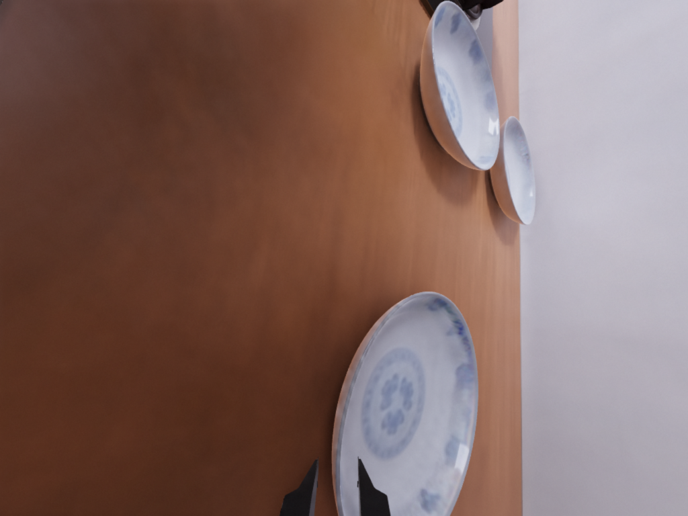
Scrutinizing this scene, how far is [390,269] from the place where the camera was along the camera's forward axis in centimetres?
24.5

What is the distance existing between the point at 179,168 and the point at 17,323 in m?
0.09

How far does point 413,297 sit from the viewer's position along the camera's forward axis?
196 millimetres

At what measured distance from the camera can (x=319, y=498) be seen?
17.5cm

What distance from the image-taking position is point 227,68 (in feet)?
0.50

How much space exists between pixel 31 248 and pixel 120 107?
75 millimetres

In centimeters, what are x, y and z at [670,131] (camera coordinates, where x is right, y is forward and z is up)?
(58.1, 42.6, 22.5)

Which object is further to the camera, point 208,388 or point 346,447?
point 346,447

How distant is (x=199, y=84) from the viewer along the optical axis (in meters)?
0.14

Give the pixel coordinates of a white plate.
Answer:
(469, 101)

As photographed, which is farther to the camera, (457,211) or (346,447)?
(457,211)

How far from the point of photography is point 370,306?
0.22 m

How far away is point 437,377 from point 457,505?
18.5 centimetres

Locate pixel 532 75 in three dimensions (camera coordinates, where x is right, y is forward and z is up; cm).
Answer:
(49.0, 62.4, 47.5)

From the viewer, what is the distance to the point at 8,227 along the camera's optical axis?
9.4 centimetres

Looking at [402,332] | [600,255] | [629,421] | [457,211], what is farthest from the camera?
[600,255]

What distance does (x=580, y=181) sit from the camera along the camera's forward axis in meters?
0.50

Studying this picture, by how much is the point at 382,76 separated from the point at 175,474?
356 mm
